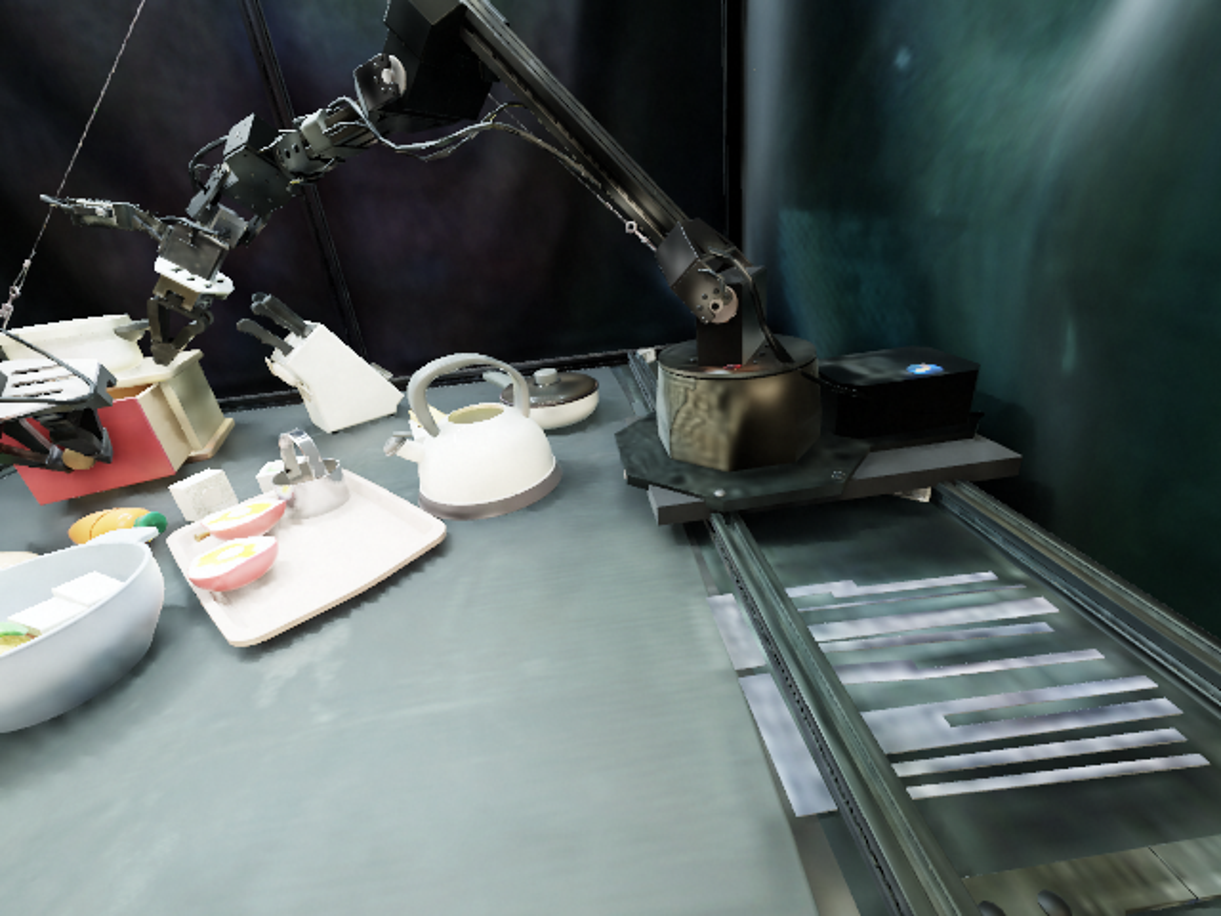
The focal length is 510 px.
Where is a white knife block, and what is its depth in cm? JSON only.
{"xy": [329, 409], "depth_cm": 63.9}
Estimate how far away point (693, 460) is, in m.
0.399
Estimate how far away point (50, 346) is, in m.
0.532
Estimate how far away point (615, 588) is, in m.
0.326
